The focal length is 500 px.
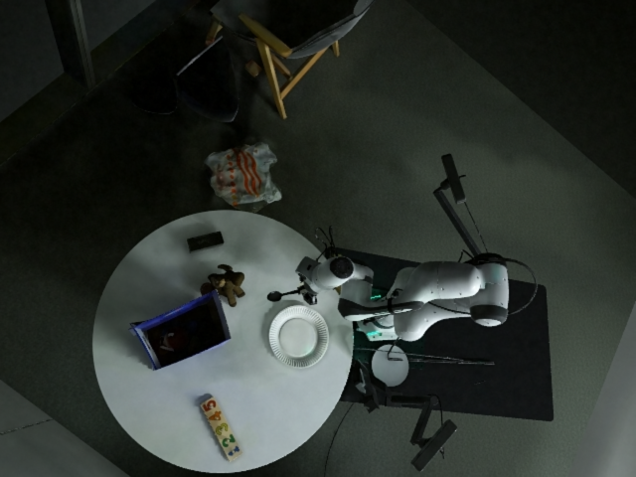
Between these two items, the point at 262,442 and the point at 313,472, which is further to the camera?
the point at 313,472

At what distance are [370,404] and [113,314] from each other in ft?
3.28

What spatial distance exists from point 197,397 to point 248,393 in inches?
6.85

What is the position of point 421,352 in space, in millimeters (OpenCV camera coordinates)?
(435, 477, 2100)

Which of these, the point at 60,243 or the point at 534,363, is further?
the point at 60,243

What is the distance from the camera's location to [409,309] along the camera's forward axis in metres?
1.47

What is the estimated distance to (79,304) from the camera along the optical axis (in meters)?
2.63

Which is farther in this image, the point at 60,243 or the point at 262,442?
the point at 60,243

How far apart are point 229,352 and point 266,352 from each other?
0.13 m

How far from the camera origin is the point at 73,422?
2.47m

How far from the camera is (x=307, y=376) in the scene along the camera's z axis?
1809 millimetres

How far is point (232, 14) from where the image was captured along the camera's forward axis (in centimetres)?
295.5

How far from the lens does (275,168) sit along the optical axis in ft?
10.46

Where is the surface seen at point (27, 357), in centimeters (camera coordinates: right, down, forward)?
(-144.3, 59.0, 248.9)

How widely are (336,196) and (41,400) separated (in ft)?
6.54

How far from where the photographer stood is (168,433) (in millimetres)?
1619

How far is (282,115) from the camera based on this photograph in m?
3.27
